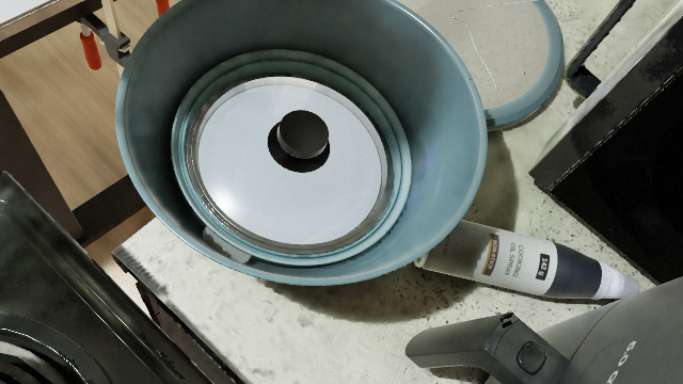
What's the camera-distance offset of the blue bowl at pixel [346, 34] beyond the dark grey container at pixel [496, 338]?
Approx. 199 mm
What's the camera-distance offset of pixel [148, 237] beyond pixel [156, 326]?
Approx. 86 mm
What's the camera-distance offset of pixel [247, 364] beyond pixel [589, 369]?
Approx. 150 mm
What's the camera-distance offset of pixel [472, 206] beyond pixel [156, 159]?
Approx. 110 mm
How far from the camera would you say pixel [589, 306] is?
Approx. 575 mm
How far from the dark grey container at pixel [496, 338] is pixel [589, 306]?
Approx. 247 mm
